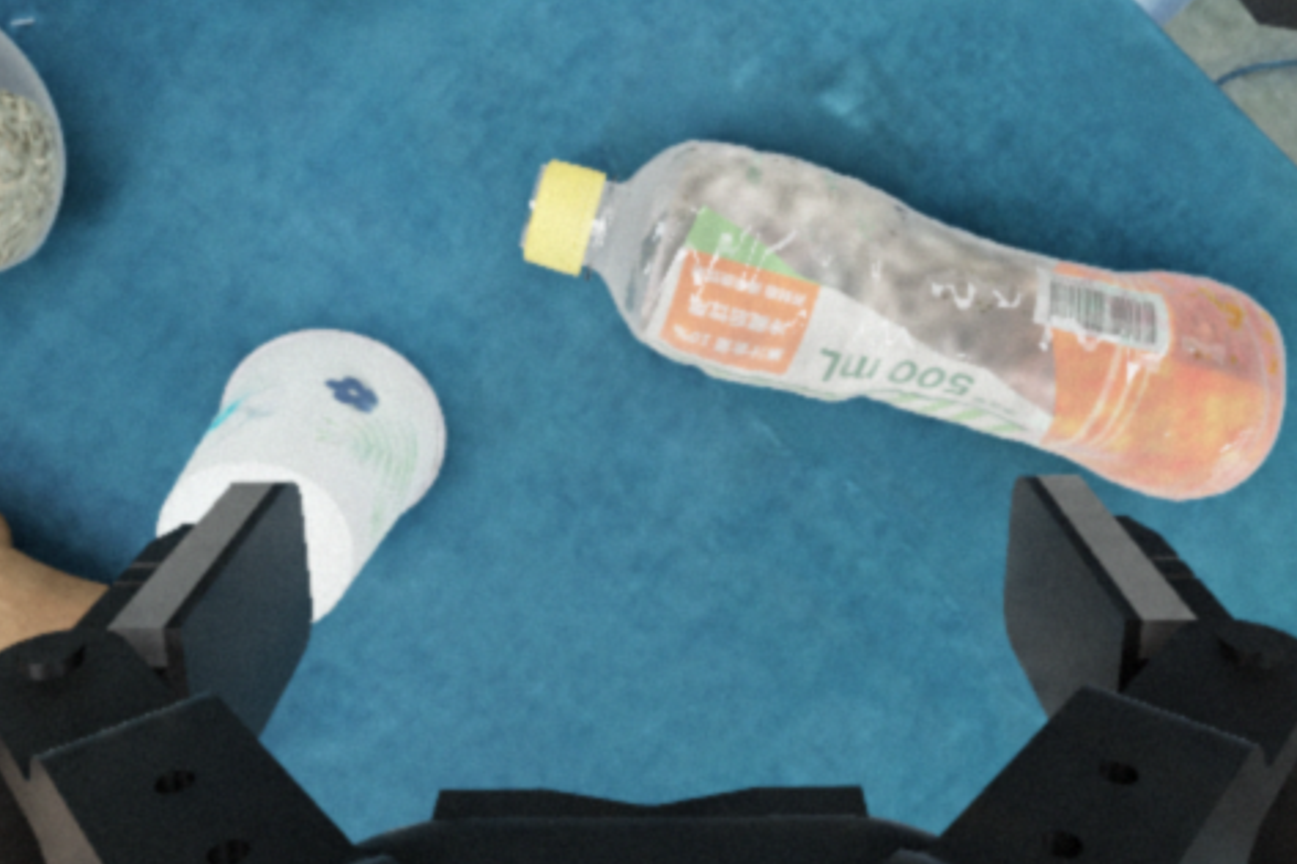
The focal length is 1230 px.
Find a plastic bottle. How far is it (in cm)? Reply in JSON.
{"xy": [681, 270], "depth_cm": 32.5}
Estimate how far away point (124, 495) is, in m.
0.417
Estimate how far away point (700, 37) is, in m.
0.370
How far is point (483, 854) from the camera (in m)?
0.082
